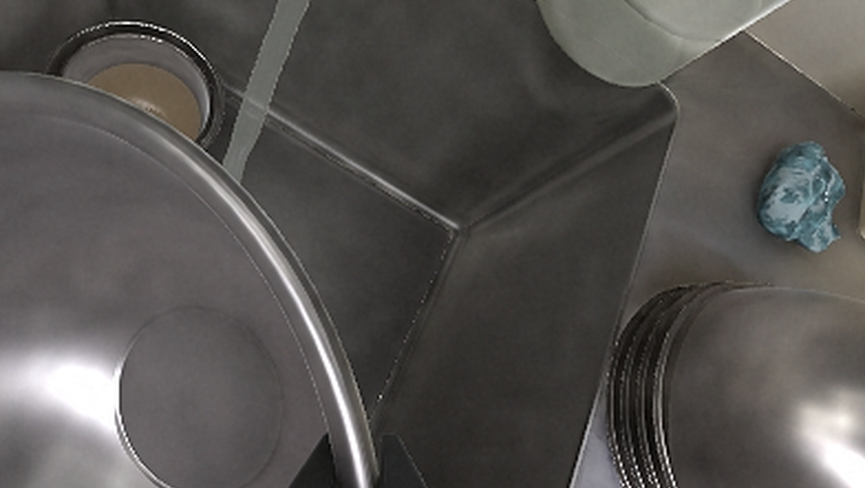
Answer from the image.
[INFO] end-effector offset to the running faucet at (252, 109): 6.8 centimeters to the left, then 3.1 centimeters up, then 22.6 centimeters forward.
